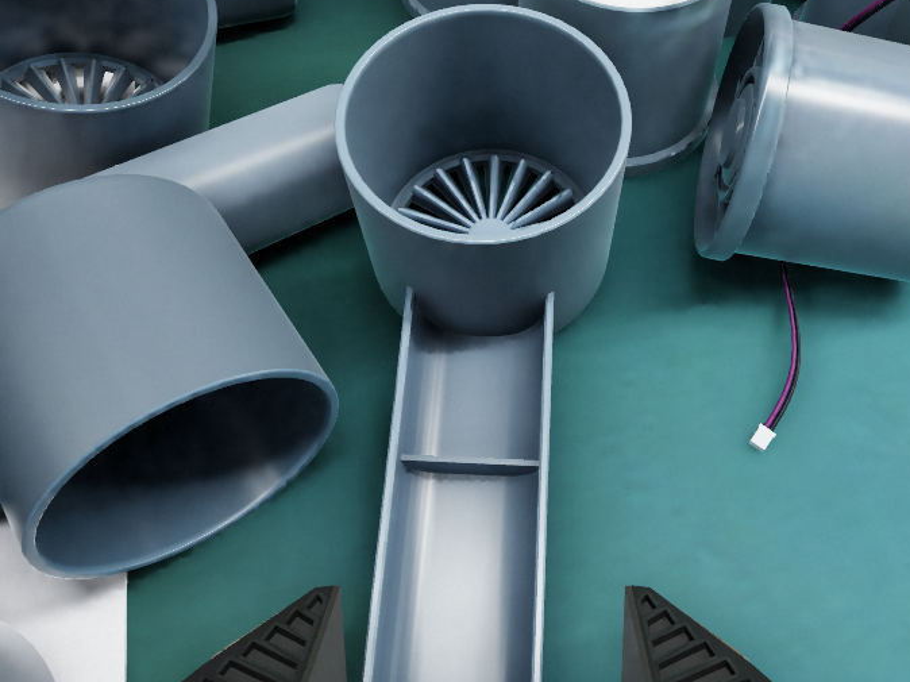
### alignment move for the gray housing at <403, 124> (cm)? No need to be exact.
left: 2 cm, up: 8 cm

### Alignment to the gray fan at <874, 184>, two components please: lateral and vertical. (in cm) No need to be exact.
right: 8 cm, up: 8 cm

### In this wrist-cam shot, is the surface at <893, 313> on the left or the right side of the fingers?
right

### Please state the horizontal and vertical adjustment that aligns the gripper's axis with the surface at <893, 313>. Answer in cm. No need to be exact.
right: 10 cm, up: 4 cm

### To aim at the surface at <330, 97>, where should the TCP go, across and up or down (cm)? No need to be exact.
left: 4 cm, up: 9 cm

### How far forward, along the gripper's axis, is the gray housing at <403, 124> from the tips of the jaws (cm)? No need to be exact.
8 cm

